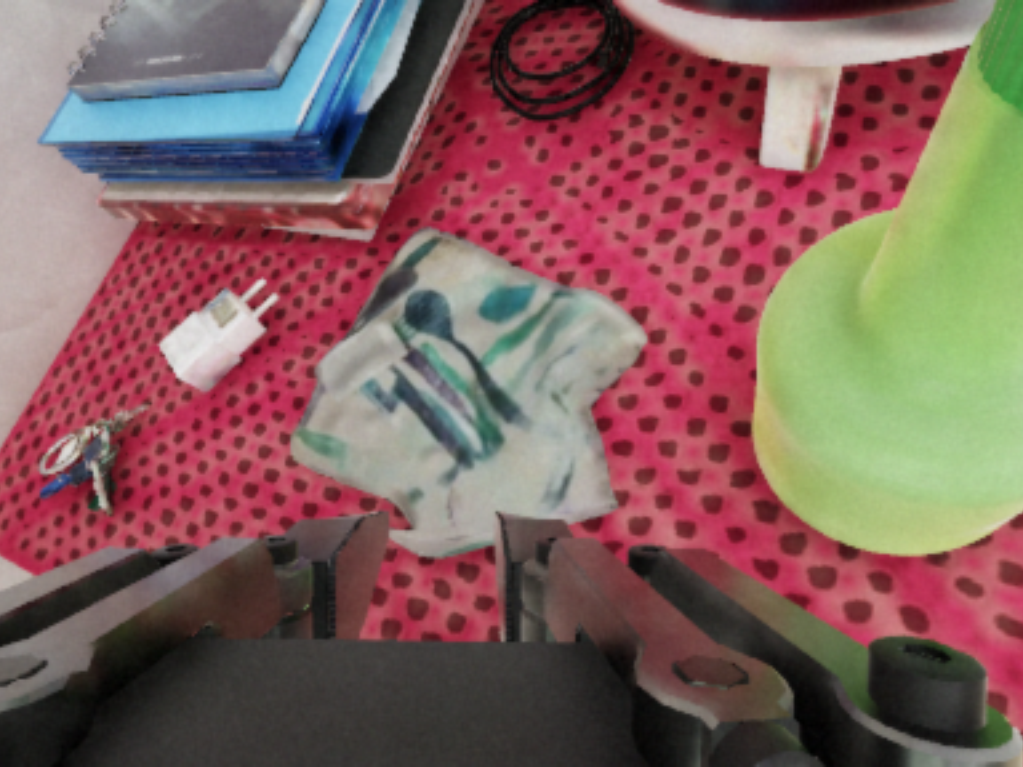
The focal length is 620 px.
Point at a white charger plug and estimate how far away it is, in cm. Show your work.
Pixel: (206, 363)
Edge pixels: (202, 309), (245, 351)
Size in pixels = sqrt((245 - 202)**2 + (351 - 309)**2) = 60 px
Physical size ~ 3.5 cm
Distance from the camera = focal length * physical size / size in pixels = 620 * 3.5 / 60 = 36.2 cm
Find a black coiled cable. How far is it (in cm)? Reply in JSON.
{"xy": [510, 30], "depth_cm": 38.2}
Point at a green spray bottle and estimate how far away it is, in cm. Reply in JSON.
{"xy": [971, 352], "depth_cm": 12.6}
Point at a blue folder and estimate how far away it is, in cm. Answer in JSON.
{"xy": [174, 126], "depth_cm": 33.7}
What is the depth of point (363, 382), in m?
0.310
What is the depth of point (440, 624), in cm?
25.2
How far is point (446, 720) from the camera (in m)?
0.051
